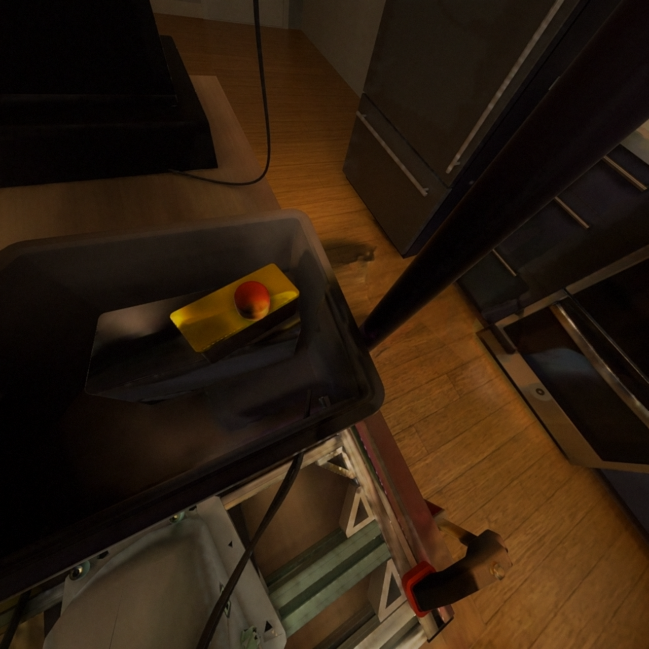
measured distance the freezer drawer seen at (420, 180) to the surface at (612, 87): 1.40 m
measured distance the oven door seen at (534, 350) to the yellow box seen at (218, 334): 1.42 m
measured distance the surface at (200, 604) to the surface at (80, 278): 0.30 m
